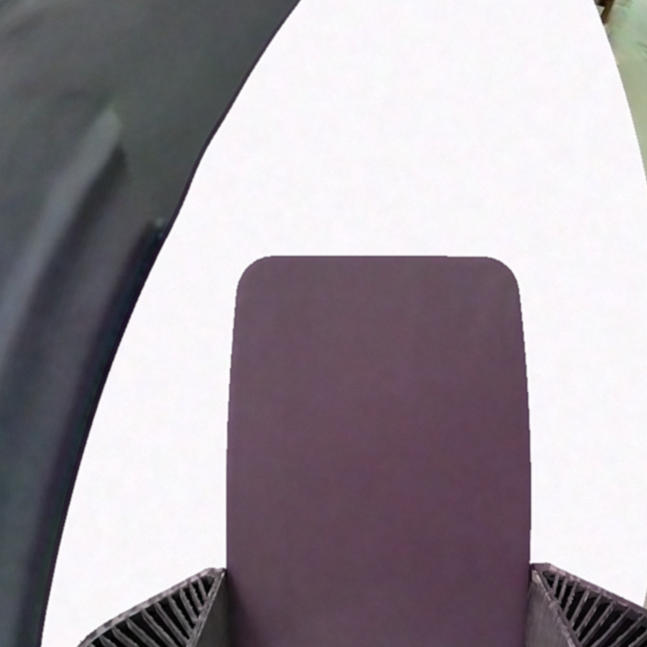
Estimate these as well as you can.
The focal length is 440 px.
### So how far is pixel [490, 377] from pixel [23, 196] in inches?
7.9 inches

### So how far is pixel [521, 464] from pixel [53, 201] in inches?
7.7 inches

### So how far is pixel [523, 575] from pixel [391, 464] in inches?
1.8 inches

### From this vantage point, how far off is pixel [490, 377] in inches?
4.2 inches

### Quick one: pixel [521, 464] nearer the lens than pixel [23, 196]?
Yes

